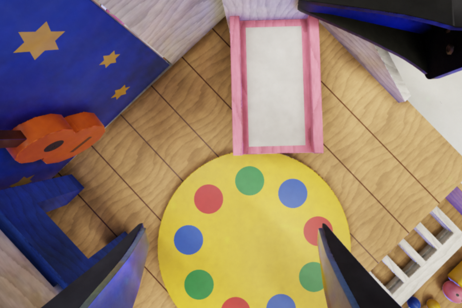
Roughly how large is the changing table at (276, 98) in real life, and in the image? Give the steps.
True size ≈ 7.2 cm
Opposite edges: (274, 19), (278, 153)
Size in pixels = √((278 − 274)² + (153 − 19)²) = 134 px
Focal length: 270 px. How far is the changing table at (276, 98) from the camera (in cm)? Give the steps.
Depth = focal length × true size ÷ size in pixels = 270 × 7.2 ÷ 134 = 14.5 cm
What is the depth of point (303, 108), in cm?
14.2
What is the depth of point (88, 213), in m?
0.189
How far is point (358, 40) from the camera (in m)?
0.172
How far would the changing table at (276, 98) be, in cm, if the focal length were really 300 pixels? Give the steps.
Depth = focal length × true size ÷ size in pixels = 300 × 7.2 ÷ 134 = 16.1 cm
